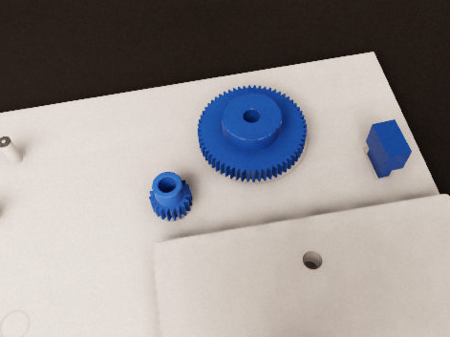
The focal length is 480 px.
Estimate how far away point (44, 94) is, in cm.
32.0
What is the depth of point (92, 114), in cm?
29.9
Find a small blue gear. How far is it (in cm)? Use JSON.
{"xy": [166, 195], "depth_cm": 24.1}
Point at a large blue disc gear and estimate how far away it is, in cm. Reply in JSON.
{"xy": [266, 128], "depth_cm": 25.8}
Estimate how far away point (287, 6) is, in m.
0.346
